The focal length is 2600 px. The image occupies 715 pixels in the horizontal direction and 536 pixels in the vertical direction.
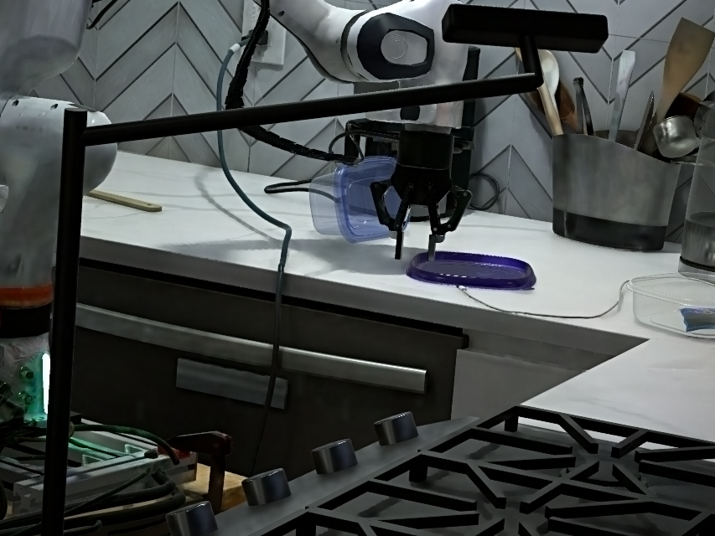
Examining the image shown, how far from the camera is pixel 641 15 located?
3805 mm

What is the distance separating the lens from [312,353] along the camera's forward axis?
337.2cm

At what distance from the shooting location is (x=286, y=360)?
3.387m

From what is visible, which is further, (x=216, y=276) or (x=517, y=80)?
(x=216, y=276)

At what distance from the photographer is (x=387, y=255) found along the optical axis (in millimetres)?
3568

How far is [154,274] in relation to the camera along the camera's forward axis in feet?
11.635

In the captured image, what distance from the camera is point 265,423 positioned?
11.124 ft

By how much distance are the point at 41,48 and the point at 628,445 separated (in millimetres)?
944

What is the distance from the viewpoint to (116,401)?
3.574 m

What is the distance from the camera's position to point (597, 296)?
3407 millimetres

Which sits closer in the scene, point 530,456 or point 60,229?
point 530,456

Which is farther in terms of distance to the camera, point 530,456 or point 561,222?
point 561,222

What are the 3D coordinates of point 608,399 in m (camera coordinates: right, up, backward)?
(0.277, -0.145, -2.871)

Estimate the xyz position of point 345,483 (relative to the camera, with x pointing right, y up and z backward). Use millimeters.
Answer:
(-11, -203, -2446)

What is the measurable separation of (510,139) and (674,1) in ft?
1.104

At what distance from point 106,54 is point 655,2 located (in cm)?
95.7

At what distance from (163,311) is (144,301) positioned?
0.102 feet

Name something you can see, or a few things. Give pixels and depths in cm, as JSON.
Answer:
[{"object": "metal dipper", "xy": [675, 142], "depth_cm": 366.2}, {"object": "utensil holder", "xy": [598, 193], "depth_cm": 374.1}, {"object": "wooden spatula", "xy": [681, 68], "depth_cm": 370.4}, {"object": "purple lid", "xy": [508, 270], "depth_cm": 351.9}]
